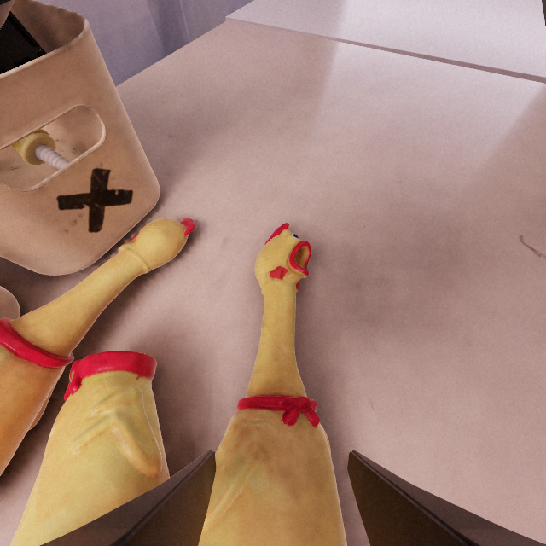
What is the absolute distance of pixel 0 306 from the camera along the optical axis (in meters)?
0.18

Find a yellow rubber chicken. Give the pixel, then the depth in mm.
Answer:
(37,374), 144 mm

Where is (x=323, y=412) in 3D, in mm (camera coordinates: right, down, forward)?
(39, 106, 173)

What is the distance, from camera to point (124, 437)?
11.6cm

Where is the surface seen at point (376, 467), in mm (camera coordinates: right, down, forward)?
(36, 68, 79)

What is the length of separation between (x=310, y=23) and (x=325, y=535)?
2.806ft

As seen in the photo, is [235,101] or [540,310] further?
[235,101]

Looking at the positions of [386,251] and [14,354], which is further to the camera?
[386,251]

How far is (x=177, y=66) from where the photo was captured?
0.44m

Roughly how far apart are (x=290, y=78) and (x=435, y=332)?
47.8cm

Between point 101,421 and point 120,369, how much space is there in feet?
0.10

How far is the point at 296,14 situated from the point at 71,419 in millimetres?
890

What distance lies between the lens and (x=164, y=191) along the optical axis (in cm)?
28.2

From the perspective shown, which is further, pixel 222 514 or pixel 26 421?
pixel 26 421

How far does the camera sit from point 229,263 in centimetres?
23.5

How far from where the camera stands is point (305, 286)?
0.22 m

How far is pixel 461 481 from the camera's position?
155mm

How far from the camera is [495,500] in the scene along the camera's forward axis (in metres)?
0.15
